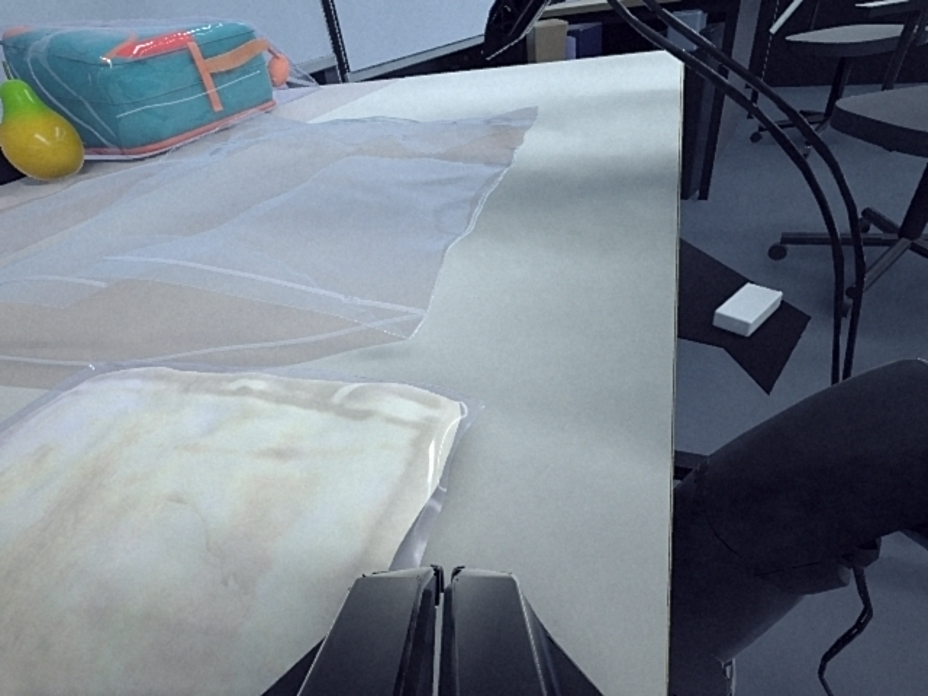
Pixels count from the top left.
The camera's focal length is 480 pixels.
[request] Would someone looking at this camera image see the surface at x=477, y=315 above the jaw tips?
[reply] Yes.
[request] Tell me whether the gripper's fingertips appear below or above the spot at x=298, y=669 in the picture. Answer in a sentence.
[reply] In the picture, the gripper's fingertips are above the spot at x=298, y=669.
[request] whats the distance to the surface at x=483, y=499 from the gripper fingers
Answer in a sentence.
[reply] The separation between the fingertips and the surface at x=483, y=499 measures 4.0 centimeters.
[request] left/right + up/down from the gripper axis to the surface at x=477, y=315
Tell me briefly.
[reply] Move 0.8 centimeters to the right and 4.9 centimeters up.
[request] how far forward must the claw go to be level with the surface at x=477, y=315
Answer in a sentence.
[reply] For the fingertips to be even with the surface at x=477, y=315, the arm must advance 10.5 centimeters.
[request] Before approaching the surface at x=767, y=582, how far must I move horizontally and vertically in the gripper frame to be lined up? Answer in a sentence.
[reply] Move the gripper 21.8 centimeters to the right and 12.9 centimeters down.
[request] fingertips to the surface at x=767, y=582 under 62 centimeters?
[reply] yes
